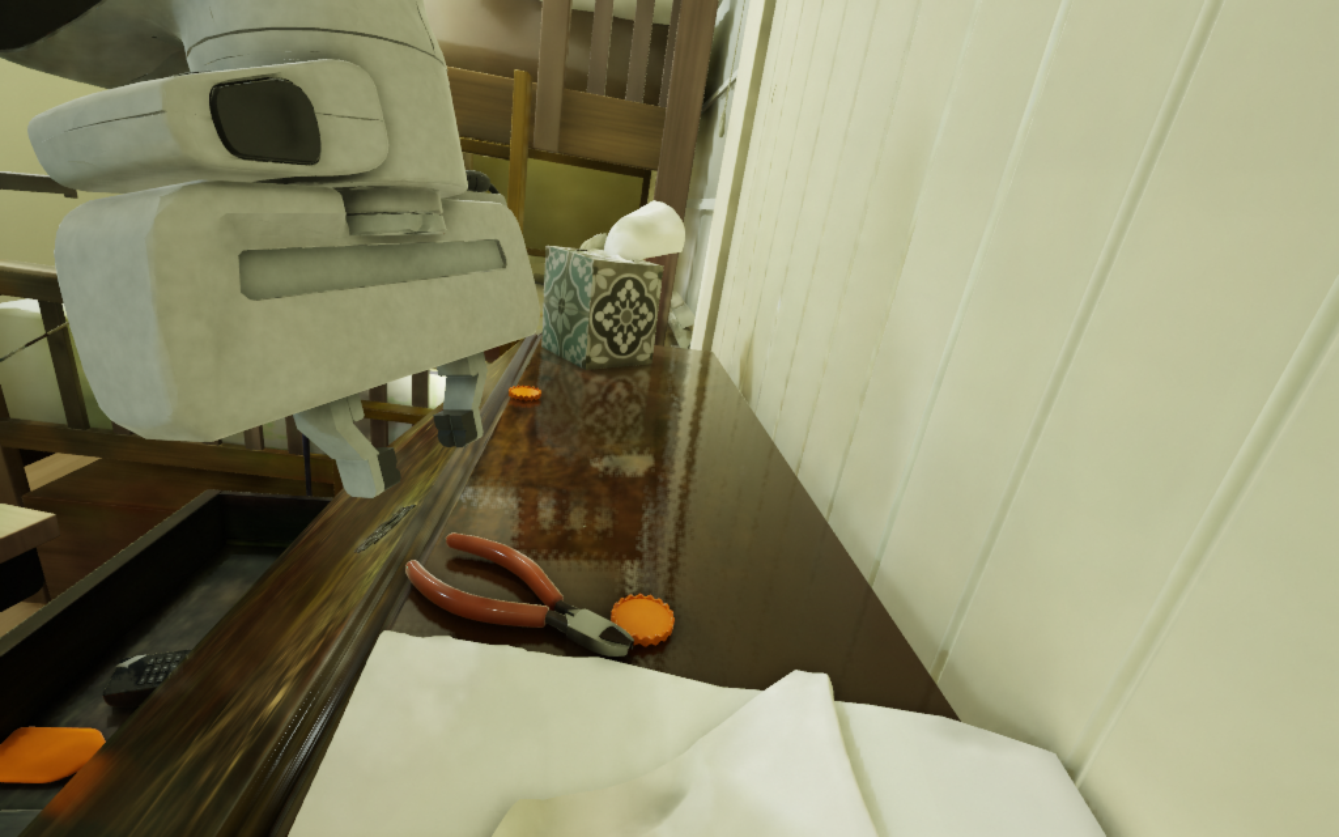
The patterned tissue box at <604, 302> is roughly 0.148 meters across.
